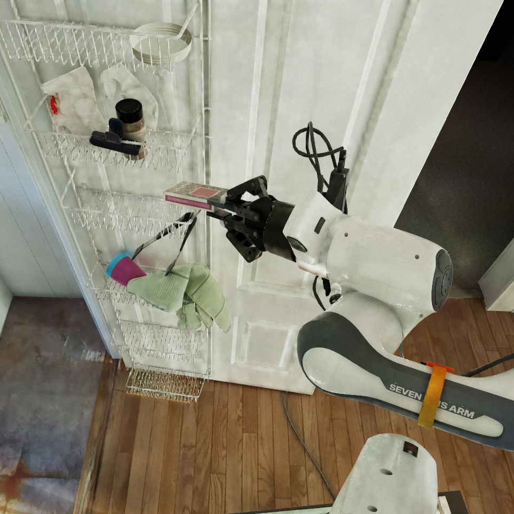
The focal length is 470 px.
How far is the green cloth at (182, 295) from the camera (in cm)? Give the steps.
Real size ≈ 24.6 cm
Edge pixels: (128, 292), (225, 299)
Apparent size = √((225 - 128)² + (299 - 292)²) = 97 px
Distance from the camera = focal length · real size / apparent size = 470 · 24.6 / 97 = 119.2 cm
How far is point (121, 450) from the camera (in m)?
1.759
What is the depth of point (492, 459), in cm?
177.2
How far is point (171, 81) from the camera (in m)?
0.782
